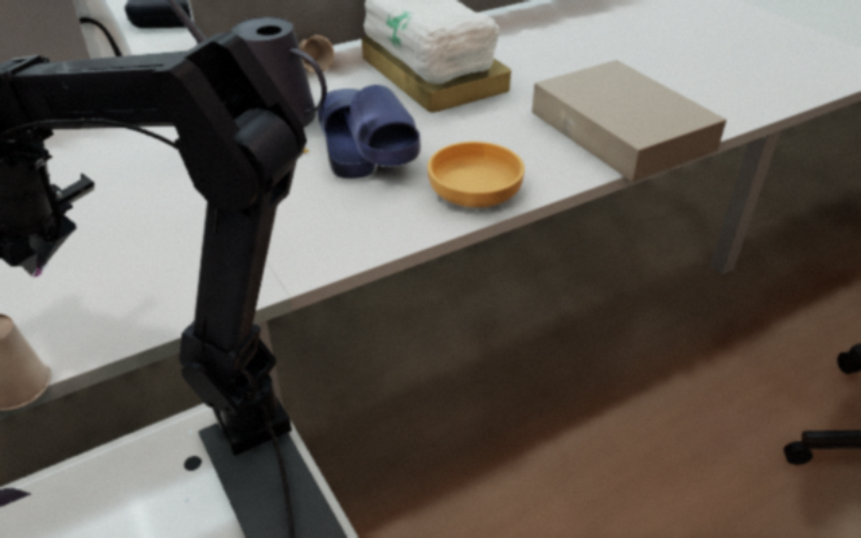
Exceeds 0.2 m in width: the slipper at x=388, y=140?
nope
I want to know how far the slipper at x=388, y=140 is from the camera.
~1.22 m
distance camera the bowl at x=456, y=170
~1.24 m
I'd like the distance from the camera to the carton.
~1.21 m
